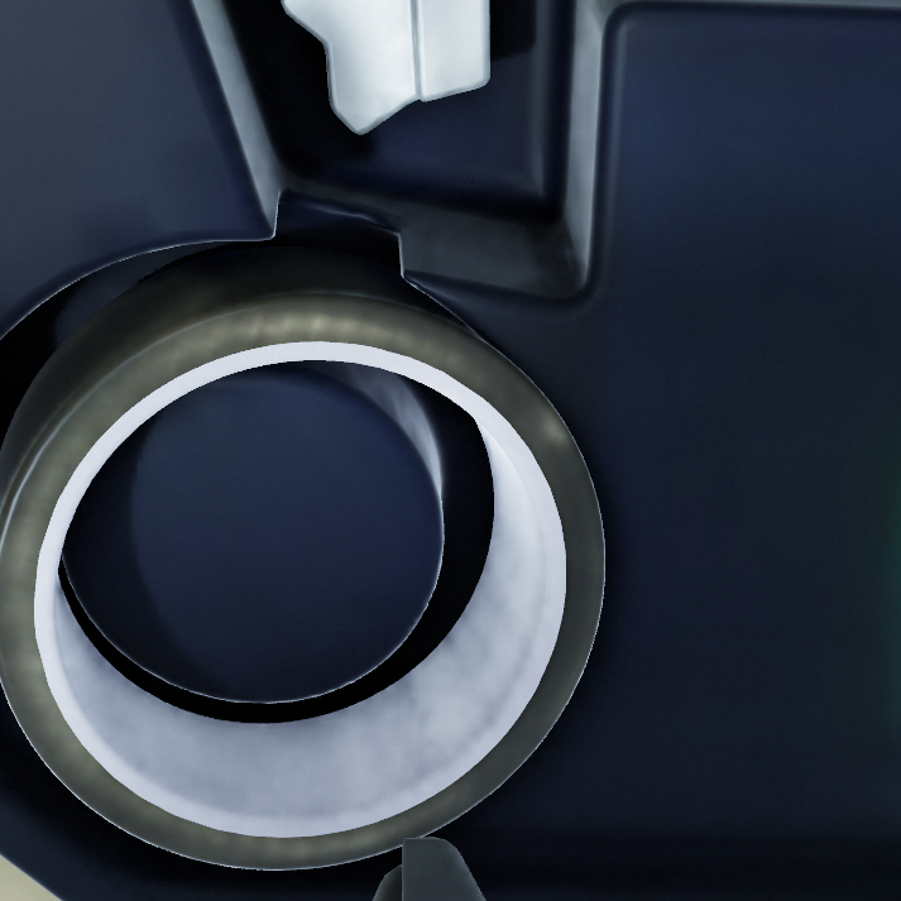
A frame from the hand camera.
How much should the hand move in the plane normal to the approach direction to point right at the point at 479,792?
To line the gripper up with the point at 479,792 in its own frame, it should move 0.006 m right and 0.014 m down.

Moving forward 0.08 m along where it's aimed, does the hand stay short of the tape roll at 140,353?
no

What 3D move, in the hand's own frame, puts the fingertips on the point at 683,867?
Shift 0.025 m right, 0.027 m down and 0.037 m forward.

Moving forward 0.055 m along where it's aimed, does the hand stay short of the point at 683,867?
no

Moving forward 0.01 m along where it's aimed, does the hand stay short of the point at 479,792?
yes

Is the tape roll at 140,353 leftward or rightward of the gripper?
It's left for the tape roll at 140,353.

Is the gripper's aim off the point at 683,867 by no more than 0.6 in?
no

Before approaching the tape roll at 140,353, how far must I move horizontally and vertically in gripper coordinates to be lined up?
Move 0.022 m left and 0.027 m up.

